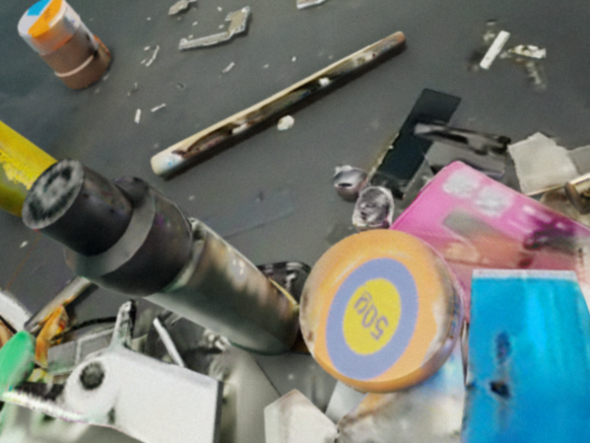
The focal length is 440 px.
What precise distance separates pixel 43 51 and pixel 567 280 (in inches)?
10.72

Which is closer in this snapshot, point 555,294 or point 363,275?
point 555,294

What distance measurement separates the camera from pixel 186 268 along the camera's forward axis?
0.307 feet

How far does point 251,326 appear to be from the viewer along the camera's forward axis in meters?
0.121

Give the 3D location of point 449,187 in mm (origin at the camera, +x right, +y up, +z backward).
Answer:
(54, 12, -150)

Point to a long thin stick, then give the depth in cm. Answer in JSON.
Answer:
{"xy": [249, 115], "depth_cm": 19.8}

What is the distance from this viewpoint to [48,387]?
162mm

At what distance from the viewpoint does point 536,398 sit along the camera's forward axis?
0.092 meters

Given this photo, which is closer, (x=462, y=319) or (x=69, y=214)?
(x=69, y=214)

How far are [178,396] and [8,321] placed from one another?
0.108 m

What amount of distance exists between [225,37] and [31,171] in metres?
0.118

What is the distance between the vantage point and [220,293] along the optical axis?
0.103 m

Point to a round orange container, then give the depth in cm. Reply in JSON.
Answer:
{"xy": [386, 278], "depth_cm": 12.7}

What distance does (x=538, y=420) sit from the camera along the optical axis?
8.8 cm

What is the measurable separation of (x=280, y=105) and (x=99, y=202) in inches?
5.09

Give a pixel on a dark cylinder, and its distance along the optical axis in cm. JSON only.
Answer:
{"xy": [99, 233], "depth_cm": 8.0}

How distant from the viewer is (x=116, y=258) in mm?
83

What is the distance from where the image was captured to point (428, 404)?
117mm

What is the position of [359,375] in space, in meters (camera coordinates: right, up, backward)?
(0.017, -0.040, -0.118)

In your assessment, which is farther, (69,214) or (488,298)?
(488,298)
